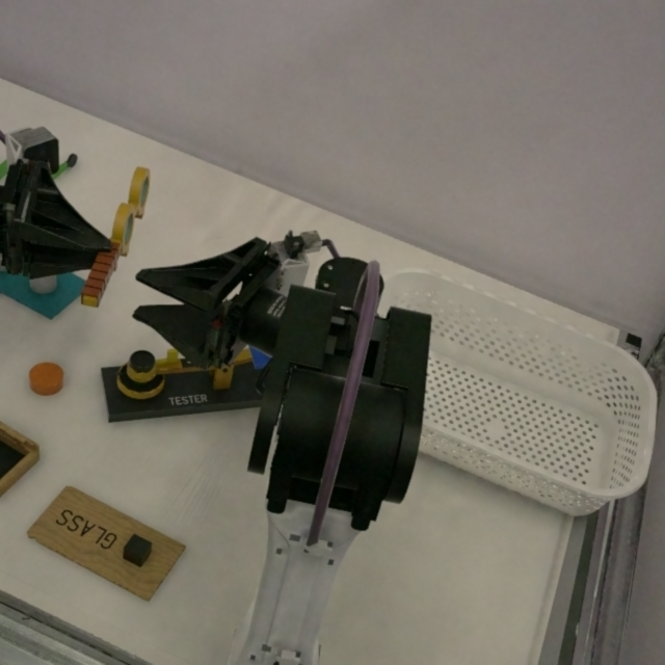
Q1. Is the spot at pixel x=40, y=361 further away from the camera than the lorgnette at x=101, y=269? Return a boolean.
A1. True

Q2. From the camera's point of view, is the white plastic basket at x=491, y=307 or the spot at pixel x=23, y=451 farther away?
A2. white plastic basket at x=491, y=307

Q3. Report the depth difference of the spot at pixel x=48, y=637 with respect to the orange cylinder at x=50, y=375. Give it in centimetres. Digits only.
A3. -18.6

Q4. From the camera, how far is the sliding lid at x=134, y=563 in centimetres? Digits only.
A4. 86.6

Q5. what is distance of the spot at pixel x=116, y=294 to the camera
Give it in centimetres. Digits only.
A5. 111.9

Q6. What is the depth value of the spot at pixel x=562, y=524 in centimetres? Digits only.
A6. 100.7

